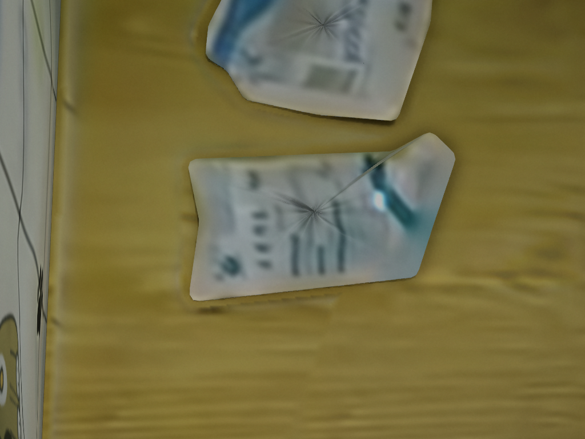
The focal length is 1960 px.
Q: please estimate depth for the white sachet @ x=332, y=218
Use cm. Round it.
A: 98 cm.
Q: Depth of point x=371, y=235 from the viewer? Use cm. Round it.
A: 97 cm.
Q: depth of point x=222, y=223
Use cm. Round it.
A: 98 cm.
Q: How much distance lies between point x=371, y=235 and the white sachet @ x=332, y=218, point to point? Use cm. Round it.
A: 2 cm.
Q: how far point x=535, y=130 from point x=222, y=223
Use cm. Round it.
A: 17 cm.
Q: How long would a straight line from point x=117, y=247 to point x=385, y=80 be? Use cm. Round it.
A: 16 cm.
